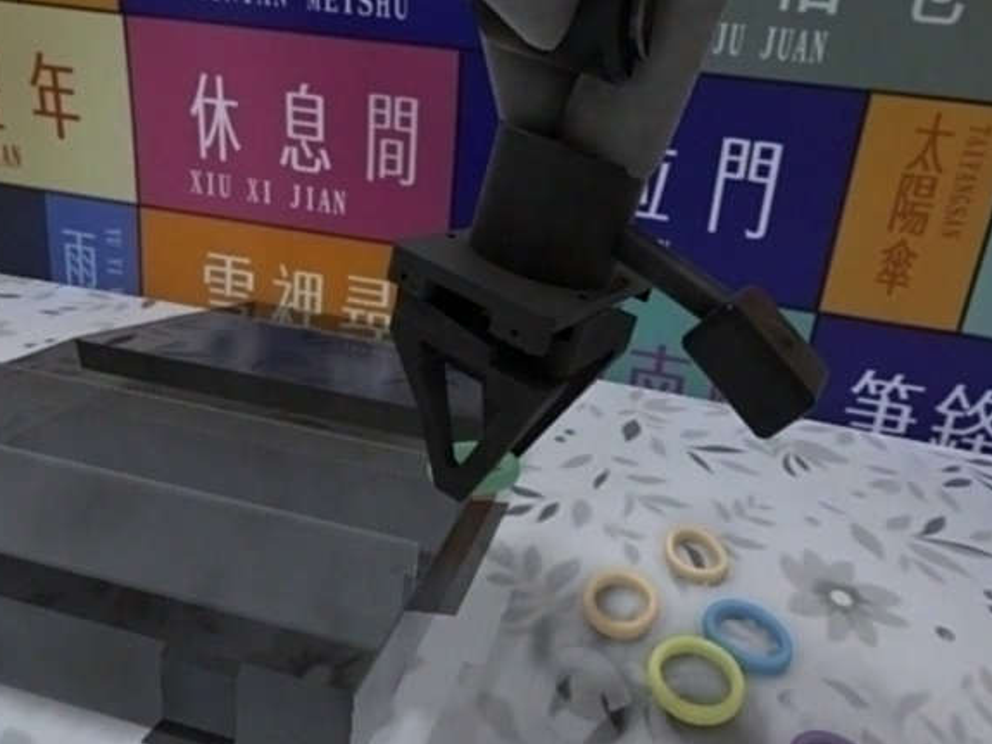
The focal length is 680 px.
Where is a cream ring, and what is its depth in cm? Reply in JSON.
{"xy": [694, 535], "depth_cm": 39.1}
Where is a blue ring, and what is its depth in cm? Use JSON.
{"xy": [785, 658], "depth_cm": 30.7}
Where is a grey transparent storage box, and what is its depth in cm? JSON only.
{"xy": [311, 694], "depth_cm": 22.2}
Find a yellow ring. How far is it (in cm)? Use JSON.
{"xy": [723, 656], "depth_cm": 30.4}
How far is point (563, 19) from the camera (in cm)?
18.0
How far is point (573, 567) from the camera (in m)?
0.360
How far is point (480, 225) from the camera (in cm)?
24.1
